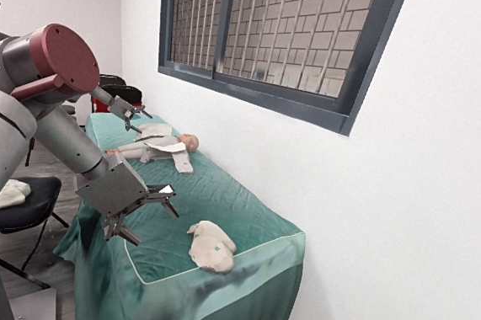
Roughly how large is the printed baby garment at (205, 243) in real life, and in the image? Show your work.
Actual size ≈ 17.2 cm
Opposite edges: (190, 228), (231, 269)
Size in pixels = √((231 - 190)² + (269 - 228)²) = 58 px
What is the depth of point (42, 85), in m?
0.202
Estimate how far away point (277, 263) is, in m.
0.729
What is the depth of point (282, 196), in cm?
90.9
